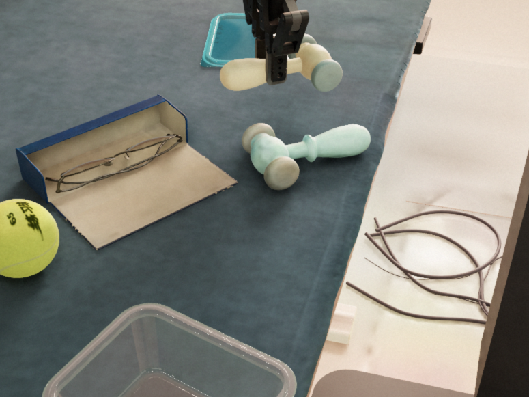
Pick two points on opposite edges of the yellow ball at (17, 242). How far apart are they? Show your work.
Actual size ~ 6.5 cm
Edge pixels: (17, 199), (17, 278)
Apparent size = 278 - 199 = 79 px
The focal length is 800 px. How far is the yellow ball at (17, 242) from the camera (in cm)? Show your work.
Depth = focal length * actual size / apparent size = 800 * 6.5 / 79 = 65.8 cm
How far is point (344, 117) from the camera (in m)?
0.888
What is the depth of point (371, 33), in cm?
105.0
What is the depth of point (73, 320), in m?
0.643
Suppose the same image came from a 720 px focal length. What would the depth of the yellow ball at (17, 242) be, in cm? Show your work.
Depth = focal length * actual size / apparent size = 720 * 6.5 / 79 = 59.2 cm
